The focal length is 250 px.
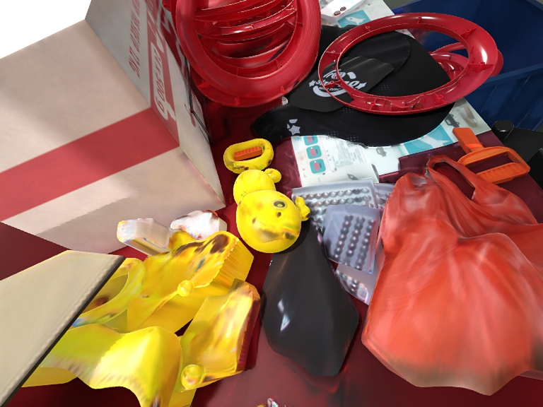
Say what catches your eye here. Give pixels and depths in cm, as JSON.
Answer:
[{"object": "red ring", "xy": [313, 37], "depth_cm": 52.0}, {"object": "printed sheet", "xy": [328, 167], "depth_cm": 41.8}, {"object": "yellow toy", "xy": [196, 258], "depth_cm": 33.4}]

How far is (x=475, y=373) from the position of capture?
0.532ft

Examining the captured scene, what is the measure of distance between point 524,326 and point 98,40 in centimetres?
38.2

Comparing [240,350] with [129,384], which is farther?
[240,350]

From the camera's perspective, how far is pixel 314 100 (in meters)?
0.491

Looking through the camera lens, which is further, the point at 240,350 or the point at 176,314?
the point at 176,314

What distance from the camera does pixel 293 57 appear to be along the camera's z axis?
1.721ft

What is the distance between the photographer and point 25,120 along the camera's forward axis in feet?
0.769

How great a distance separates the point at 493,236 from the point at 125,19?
43.6 cm

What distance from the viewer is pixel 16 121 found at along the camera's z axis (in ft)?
0.764

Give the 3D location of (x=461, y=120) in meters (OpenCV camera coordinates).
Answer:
(0.307, -0.134, 0.398)

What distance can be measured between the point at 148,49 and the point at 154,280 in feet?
1.025

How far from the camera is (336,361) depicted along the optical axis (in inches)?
10.86

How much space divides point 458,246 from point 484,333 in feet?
0.242

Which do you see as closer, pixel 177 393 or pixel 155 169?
pixel 177 393

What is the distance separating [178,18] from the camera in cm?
50.6

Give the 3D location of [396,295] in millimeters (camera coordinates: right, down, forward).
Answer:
(113, 83, 223)

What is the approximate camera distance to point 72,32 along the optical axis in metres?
0.194
